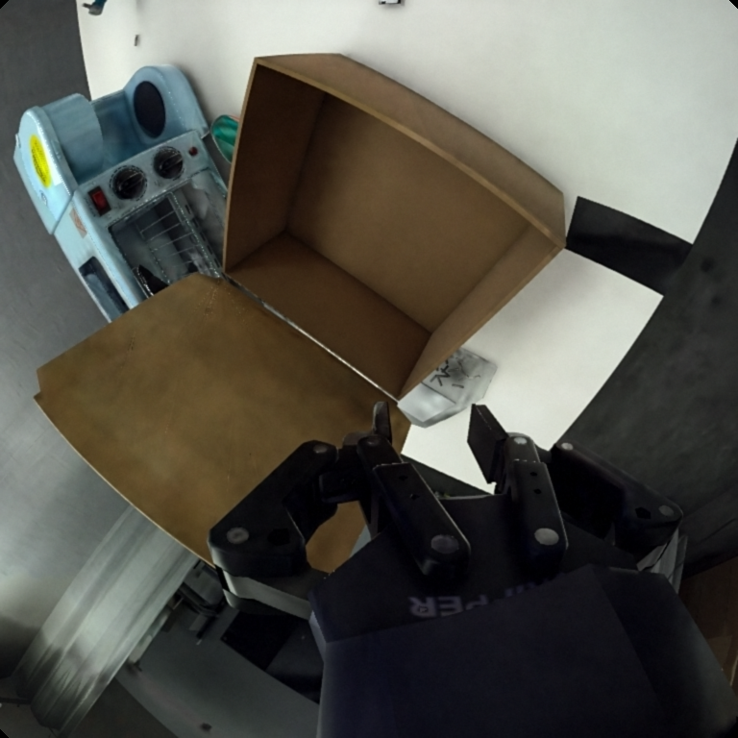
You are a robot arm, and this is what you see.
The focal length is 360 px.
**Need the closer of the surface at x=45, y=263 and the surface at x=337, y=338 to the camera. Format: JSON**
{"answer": "surface at x=337, y=338"}

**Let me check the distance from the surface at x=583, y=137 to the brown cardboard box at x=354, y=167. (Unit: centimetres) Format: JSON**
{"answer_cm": 21.6}

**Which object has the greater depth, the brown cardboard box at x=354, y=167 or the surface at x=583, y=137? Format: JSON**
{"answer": "brown cardboard box at x=354, y=167"}

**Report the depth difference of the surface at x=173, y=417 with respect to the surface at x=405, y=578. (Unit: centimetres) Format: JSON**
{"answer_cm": 16.6}

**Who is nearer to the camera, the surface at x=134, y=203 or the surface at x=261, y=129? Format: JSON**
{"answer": "surface at x=261, y=129"}

